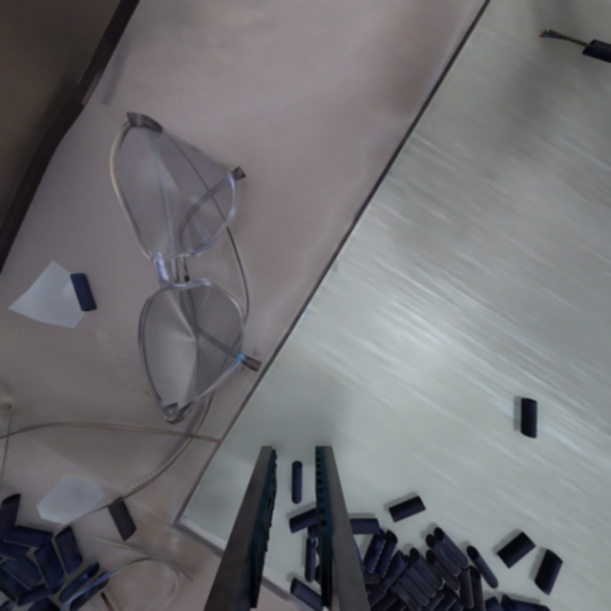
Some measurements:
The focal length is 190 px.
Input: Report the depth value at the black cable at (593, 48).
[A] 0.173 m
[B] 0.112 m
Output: [B]
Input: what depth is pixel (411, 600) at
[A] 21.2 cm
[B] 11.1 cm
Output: [B]
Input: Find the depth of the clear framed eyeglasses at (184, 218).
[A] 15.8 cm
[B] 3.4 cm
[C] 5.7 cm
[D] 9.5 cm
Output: [D]
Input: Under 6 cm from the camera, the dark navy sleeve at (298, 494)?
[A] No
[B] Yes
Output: [A]
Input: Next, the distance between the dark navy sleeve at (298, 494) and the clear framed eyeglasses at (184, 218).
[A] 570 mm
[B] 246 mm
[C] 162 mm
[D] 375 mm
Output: [C]
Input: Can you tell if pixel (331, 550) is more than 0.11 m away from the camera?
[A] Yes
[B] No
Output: [B]
